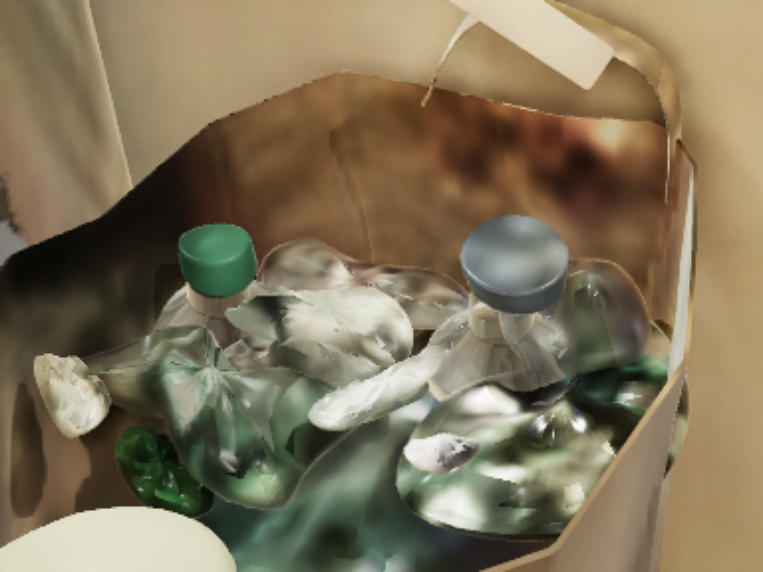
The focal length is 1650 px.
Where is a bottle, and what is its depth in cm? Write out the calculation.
Location: (535, 334)
Edges: (524, 216), (542, 386)
Apparent span = sqrt((542 - 524)^2 + (386 - 216)^2) = 171 px
Physical span ≈ 7.0 cm
Depth = focal length * physical span / apparent span = 1650 * 7.0 / 171 = 67.5 cm
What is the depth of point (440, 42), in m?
0.71
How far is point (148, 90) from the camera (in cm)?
80.0
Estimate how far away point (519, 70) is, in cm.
70.5
